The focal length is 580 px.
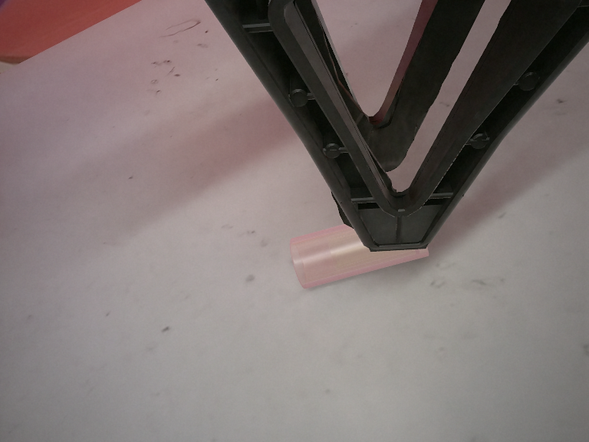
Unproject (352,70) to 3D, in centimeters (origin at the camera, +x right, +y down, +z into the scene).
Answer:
(2.6, -6.9, 26.4)

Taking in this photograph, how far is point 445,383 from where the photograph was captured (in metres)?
0.134

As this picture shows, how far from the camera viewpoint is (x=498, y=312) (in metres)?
0.144

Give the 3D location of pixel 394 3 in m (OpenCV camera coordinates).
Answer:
(0.053, -0.114, 0.304)

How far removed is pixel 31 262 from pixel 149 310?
0.074m

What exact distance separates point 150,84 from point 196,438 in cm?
23.5

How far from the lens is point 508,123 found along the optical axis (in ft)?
0.325

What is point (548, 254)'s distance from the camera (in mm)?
152

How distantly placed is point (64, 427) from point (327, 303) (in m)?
0.082

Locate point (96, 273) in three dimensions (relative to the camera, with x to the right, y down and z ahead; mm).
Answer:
(-73, 19, 212)

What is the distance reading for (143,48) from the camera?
38.2cm

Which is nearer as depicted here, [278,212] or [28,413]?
[28,413]

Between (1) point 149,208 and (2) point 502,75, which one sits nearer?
(2) point 502,75

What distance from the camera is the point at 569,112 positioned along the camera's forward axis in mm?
192

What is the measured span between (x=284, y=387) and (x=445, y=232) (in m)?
0.065

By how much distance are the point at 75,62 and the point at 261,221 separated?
10.77 inches

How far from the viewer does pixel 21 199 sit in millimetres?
276

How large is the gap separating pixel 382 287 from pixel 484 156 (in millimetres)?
65

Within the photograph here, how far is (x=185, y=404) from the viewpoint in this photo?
15.4 centimetres

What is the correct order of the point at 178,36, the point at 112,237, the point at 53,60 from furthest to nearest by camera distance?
the point at 53,60
the point at 178,36
the point at 112,237

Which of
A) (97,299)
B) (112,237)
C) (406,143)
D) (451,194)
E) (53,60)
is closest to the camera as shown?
(451,194)

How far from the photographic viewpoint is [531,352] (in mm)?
133

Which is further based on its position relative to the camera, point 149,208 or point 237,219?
point 149,208
